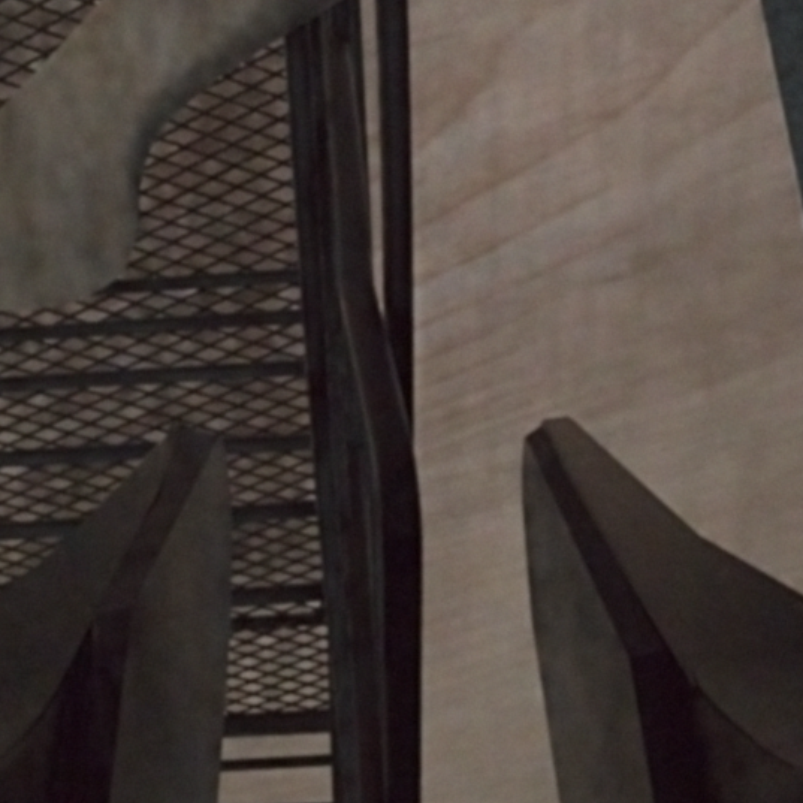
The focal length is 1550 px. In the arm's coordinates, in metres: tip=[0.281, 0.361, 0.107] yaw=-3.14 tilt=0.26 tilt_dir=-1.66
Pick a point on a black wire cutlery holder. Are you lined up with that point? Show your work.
Black wire cutlery holder: pixel (380, 672)
Where the gripper would land: (348, 212)
Error right in the picture ≈ 0.003 m
Error up in the picture ≈ -0.106 m
Picture right, in the arm's axes = (cos(yaw), sin(yaw)) = (cos(-3.14), sin(-3.14)) = (-1.000, -0.002)
Picture up, in the arm's axes = (-sin(yaw), cos(yaw)) = (0.002, -1.000)
Move = error right · picture right + error up · picture up = 0.003 · (-1.000, -0.002) + (-0.106) · (0.002, -1.000) = (-0.003, 0.106) m
New position = tip + move = (0.281, 0.361) + (-0.003, 0.106) = (0.278, 0.467) m
Distance to move = √((-0.003)² + 0.106²) = 0.106 m
Lined up (within 0.02 m)? 0.106 ≥ 0.02, so no
